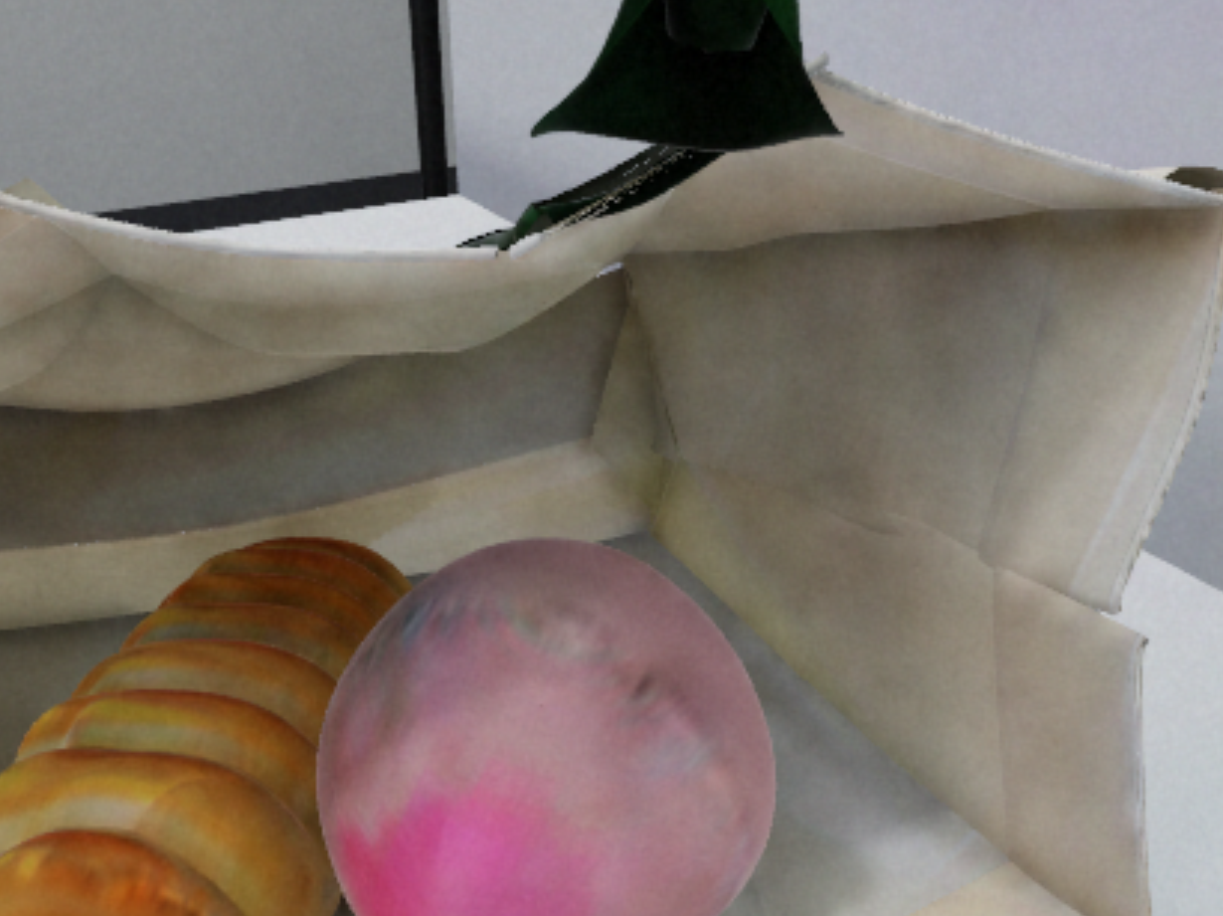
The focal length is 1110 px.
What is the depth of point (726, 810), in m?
0.161
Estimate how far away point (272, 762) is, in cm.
20.0
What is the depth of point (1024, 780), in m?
0.177
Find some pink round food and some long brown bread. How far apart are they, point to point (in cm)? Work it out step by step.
Pink round food: pixel (547, 702), depth ~ 15.5 cm
Long brown bread: pixel (219, 699), depth ~ 20.7 cm
Difference in the image plane ~ 6.1 cm
Depth difference = 20.7 - 15.5 = 5.2 cm
Straight-line distance = sqrt(difference in the image plane**2 + depth difference**2) = sqrt(6.1**2 + 5.2**2) = 8.0 cm
